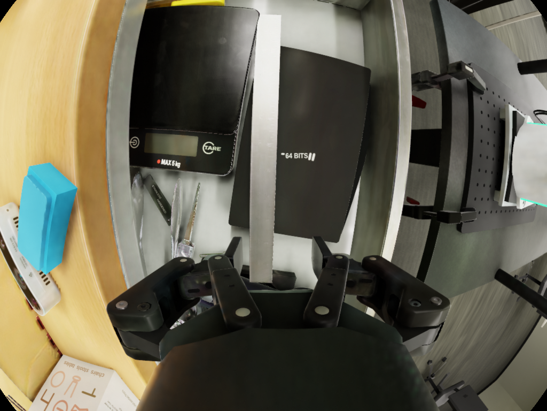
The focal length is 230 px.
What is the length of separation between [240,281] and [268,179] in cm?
15.0

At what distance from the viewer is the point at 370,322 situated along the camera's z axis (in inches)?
2.70

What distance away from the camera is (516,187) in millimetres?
242

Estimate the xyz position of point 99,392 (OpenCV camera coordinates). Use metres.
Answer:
(-0.156, 0.167, 0.109)

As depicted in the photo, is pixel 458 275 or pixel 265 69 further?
pixel 458 275

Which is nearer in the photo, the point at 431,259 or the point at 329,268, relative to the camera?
the point at 329,268

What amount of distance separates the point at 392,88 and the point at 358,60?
0.270ft

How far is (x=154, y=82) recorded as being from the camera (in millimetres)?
197

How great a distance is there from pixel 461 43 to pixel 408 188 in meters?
1.06

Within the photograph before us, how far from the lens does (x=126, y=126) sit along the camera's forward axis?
15.3 cm

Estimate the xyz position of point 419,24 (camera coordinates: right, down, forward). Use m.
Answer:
(0.927, -1.152, 0.901)

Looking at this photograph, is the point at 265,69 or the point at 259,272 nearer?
the point at 265,69

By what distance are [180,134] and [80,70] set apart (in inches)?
5.34

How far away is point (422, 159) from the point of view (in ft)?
1.43

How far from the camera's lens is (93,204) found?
0.389ft

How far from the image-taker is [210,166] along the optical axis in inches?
9.06

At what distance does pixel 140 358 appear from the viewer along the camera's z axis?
68mm
